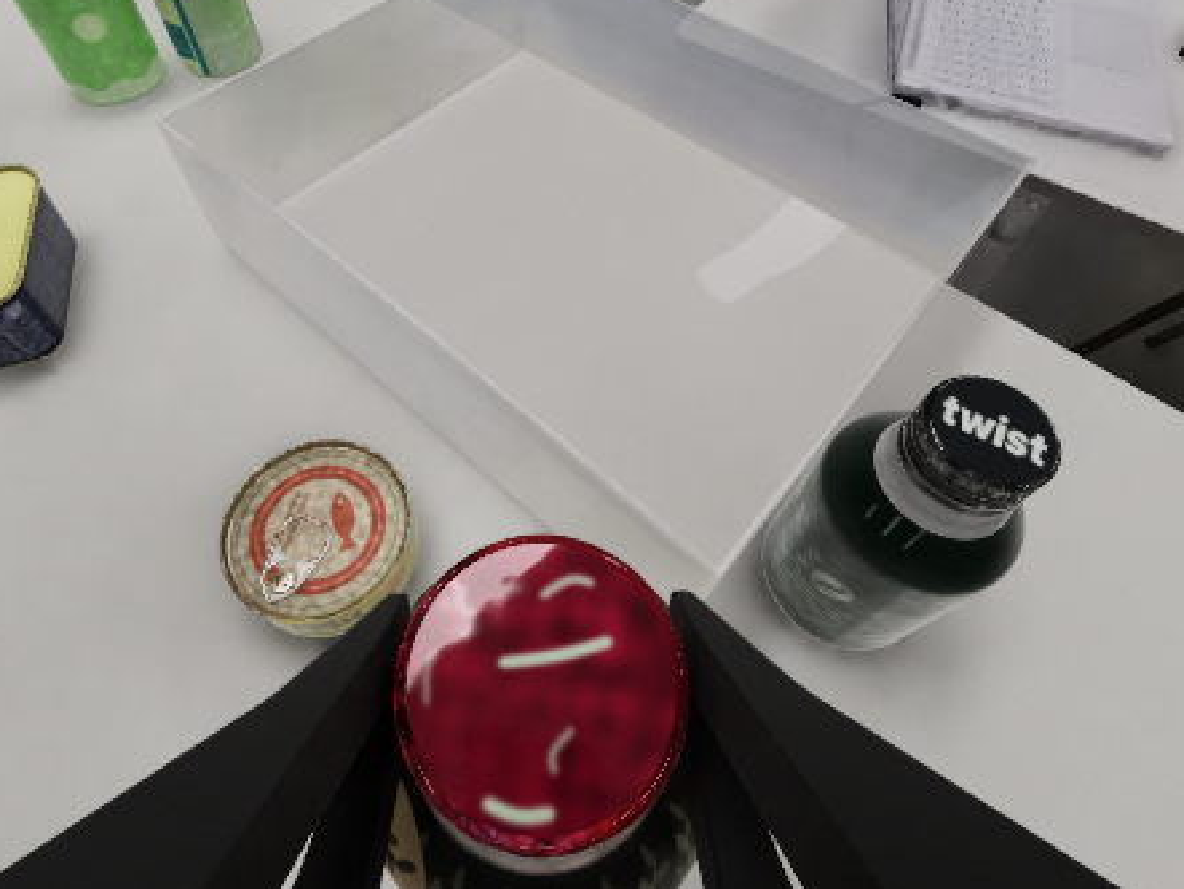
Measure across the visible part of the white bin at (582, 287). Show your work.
True size ≈ 34.6 cm
Opposite edges: (353, 14), (858, 396)
Apparent size = √((858 - 353)² + (396 - 14)²) = 633 px
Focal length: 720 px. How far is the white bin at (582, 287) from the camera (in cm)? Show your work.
Distance = focal length × true size / apparent size = 720 × 34.6 / 633 = 39.4 cm
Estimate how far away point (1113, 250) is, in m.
1.481
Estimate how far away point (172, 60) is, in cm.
52.2
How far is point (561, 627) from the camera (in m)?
0.091
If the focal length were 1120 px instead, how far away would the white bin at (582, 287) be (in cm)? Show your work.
Distance = focal length × true size / apparent size = 1120 × 34.6 / 633 = 61.2 cm
